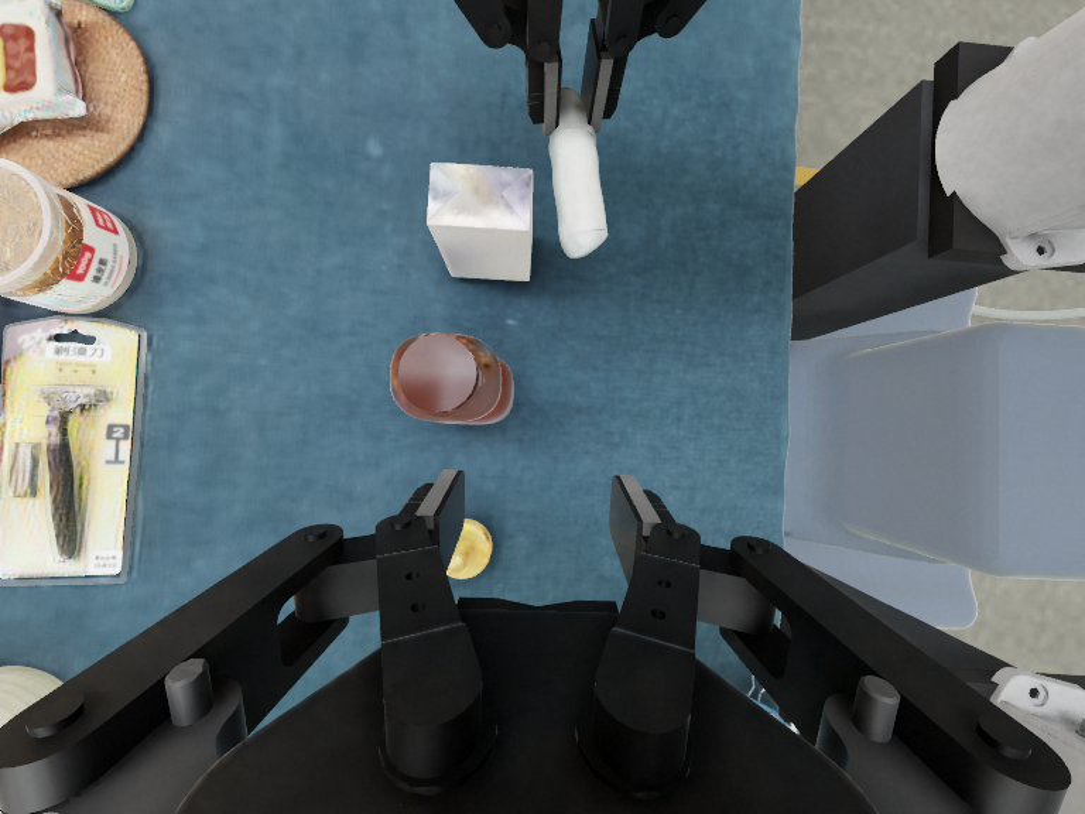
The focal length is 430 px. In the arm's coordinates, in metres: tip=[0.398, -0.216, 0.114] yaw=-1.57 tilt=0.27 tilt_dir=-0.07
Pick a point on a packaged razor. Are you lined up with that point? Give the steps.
Packaged razor: pixel (58, 435)
Going straight down, the gripper lands at: (532, 460)
Gap right in the image ≈ -0.337 m
Gap up in the image ≈ 0.010 m
Image right, in the arm's axes = (cos(yaw), sin(yaw)) = (cos(-1.57), sin(-1.57)) = (0.001, -1.000)
Image up, in the arm's axes = (-sin(yaw), cos(yaw)) = (1.000, 0.001)
Move = gap right × image right + gap up × image up = -0.337 × (0.001, -1.000) + 0.010 × (1.000, 0.001) = (0.010, 0.337) m
Goal = tip + move = (0.398, -0.216) + (0.010, 0.337) = (0.408, 0.121) m
Length of the move = √(0.010² + 0.337²) = 0.337 m
Lined up (within 0.02 m)? 0.337 ≥ 0.02, so no
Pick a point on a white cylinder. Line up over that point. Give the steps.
White cylinder: pixel (570, 197)
Going straight down, the gripper lands at: (532, 460)
Gap right in the image ≈ 0.011 m
Gap up in the image ≈ 0.132 m
Image right, in the arm's axes = (cos(yaw), sin(yaw)) = (cos(-1.57), sin(-1.57)) = (0.001, -1.000)
Image up, in the arm's axes = (-sin(yaw), cos(yaw)) = (1.000, 0.001)
Move = gap right × image right + gap up × image up = 0.011 × (0.001, -1.000) + 0.132 × (1.000, 0.001) = (0.132, -0.011) m
Goal = tip + move = (0.398, -0.216) + (0.132, -0.011) = (0.530, -0.227) m
Length of the move = √(0.132² + (-0.011)²) = 0.132 m
Lined up to begin with (within 0.02 m)? 0.132 ≥ 0.02, so no
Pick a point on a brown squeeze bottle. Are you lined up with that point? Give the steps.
Brown squeeze bottle: pixel (458, 362)
Going straight down, the gripper lands at: (532, 460)
Gap right in the image ≈ -0.039 m
Gap up in the image ≈ 0.055 m
Image right, in the arm's axes = (cos(yaw), sin(yaw)) = (cos(-1.57), sin(-1.57)) = (0.001, -1.000)
Image up, in the arm's axes = (-sin(yaw), cos(yaw)) = (1.000, 0.001)
Move = gap right × image right + gap up × image up = -0.039 × (0.001, -1.000) + 0.055 × (1.000, 0.001) = (0.055, 0.039) m
Goal = tip + move = (0.398, -0.216) + (0.055, 0.039) = (0.453, -0.177) m
Length of the move = √(0.055² + 0.039²) = 0.067 m
Lined up (within 0.02 m)? 0.067 ≥ 0.02, so no
